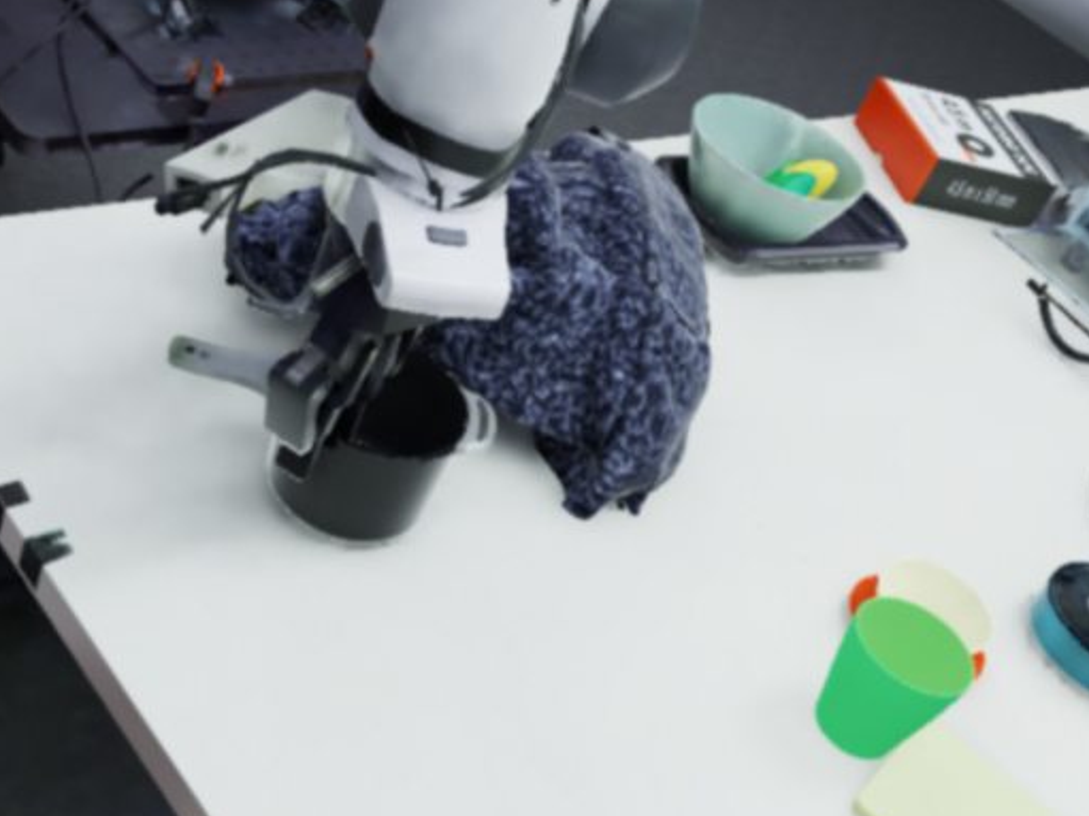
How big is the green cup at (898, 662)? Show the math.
True size: about 10.1 cm
Edge pixels: (825, 736), (941, 620)
Size in pixels = sqrt((941 - 825)^2 + (736 - 620)^2) = 164 px
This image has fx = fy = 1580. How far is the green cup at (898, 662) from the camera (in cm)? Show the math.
Depth = focal length * true size / size in pixels = 1580 * 10.1 / 164 = 97.3 cm
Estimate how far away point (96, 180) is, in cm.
129.5
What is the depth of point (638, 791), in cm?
89.4
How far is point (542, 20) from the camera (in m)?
0.704
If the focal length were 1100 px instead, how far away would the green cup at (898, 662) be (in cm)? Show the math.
Depth = focal length * true size / size in pixels = 1100 * 10.1 / 164 = 67.7 cm
